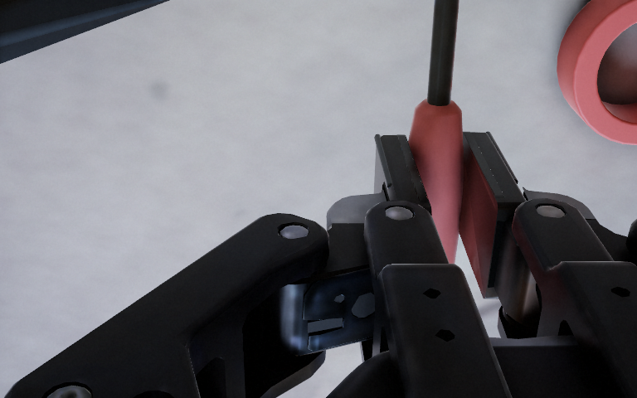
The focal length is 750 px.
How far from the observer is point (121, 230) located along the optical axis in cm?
26.8

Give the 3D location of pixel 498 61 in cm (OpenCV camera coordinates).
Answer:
(5.8, -4.5, 24.3)

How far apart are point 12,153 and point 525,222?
18.8cm

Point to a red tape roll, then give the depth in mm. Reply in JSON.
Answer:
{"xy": [603, 21], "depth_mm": 220}

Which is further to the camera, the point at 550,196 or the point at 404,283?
the point at 550,196

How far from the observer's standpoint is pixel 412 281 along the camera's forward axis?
0.337ft

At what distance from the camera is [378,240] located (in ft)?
0.395

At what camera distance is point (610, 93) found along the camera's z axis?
0.817ft

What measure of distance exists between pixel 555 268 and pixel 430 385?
0.116 feet

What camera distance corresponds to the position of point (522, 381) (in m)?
0.095

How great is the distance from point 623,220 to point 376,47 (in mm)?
113

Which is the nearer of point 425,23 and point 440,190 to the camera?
point 440,190

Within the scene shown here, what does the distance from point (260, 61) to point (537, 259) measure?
144 millimetres

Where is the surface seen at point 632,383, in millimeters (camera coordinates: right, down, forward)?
(36, 21, 85)

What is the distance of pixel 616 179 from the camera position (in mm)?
264

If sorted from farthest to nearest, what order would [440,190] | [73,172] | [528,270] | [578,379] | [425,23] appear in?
1. [73,172]
2. [425,23]
3. [440,190]
4. [528,270]
5. [578,379]

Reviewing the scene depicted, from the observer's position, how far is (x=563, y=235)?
12.2cm

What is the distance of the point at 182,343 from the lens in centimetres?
9.7
